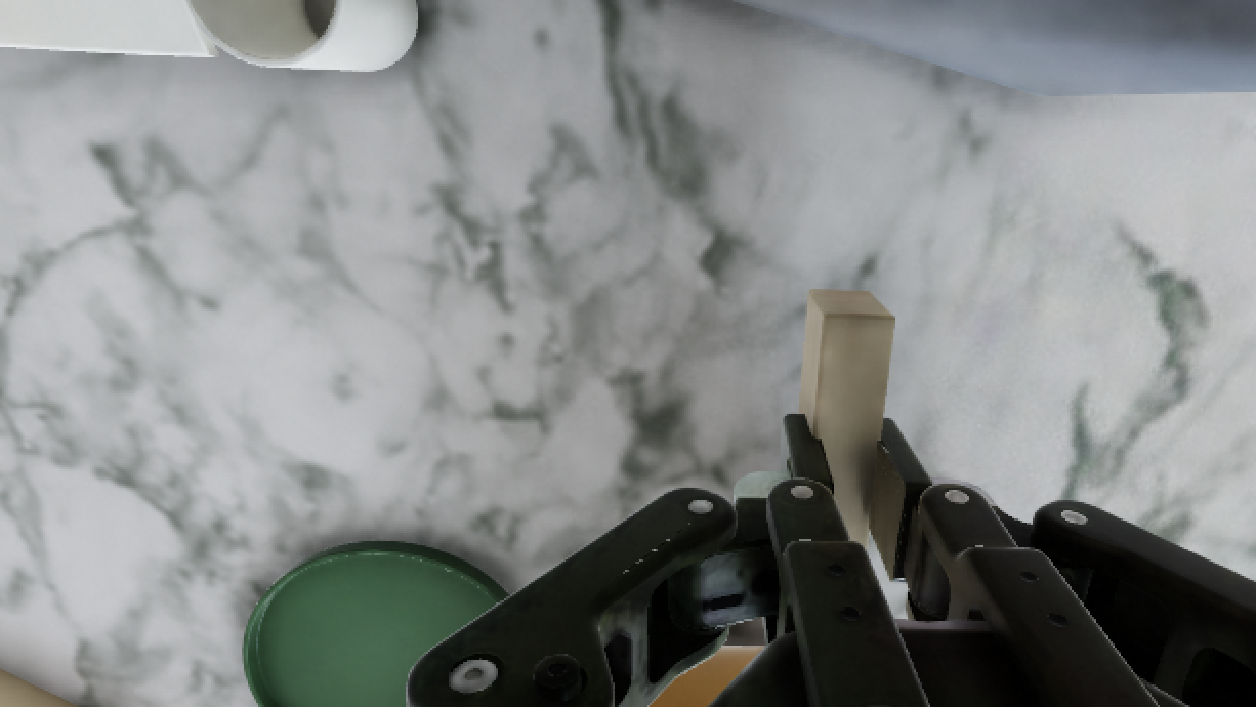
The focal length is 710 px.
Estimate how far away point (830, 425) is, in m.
0.153
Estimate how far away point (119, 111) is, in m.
0.168
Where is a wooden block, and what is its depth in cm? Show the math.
Pixel: (841, 361)
Opposite edges: (805, 414), (883, 421)
Apparent span = sqrt((883 - 805)^2 + (421 - 414)^2) = 78 px
Actual span: about 1.7 cm
Depth = focal length * actual span / apparent span = 710 * 1.7 / 78 = 15.5 cm
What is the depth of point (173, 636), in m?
0.215
